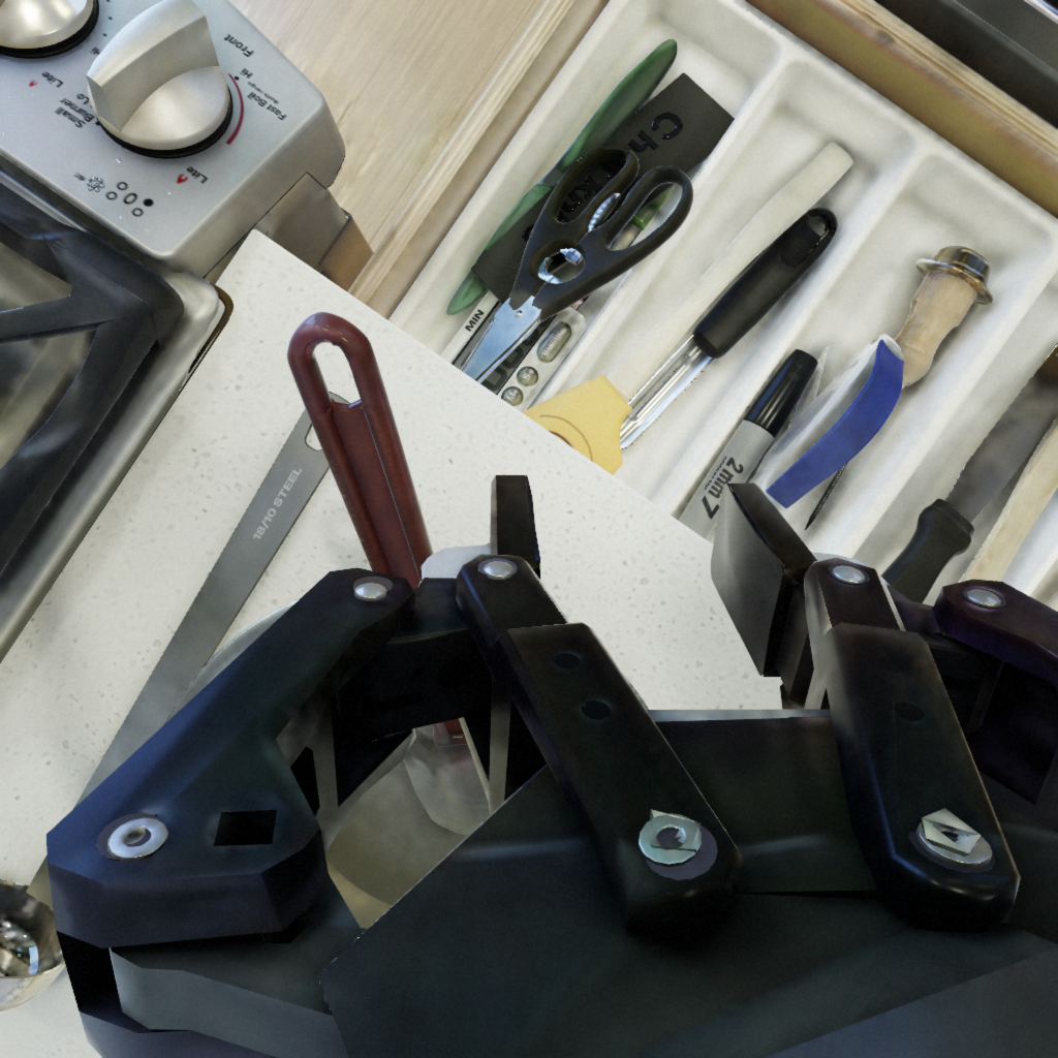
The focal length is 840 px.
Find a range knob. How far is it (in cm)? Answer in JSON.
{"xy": [153, 89], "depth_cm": 32.5}
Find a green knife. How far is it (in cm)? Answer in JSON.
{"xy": [599, 122], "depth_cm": 50.1}
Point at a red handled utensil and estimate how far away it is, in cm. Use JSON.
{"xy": [384, 478], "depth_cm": 22.0}
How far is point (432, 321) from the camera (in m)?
0.505
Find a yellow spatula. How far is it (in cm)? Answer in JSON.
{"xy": [594, 426], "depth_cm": 46.1}
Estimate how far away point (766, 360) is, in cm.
47.2
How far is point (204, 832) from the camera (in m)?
0.076
